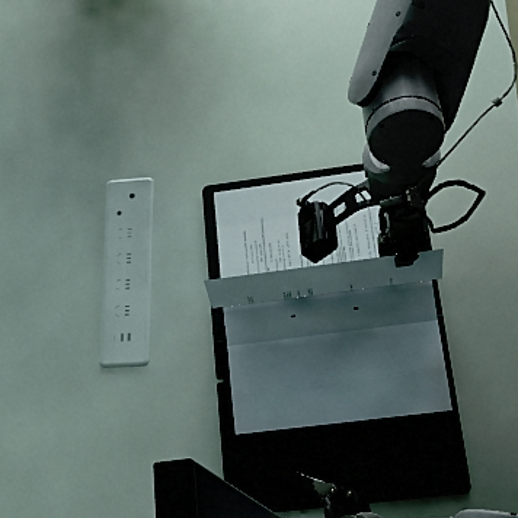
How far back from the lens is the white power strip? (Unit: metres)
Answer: Roughly 1.3 metres
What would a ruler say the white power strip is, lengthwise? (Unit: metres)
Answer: Roughly 0.3 metres
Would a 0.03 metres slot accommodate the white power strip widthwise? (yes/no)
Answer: No
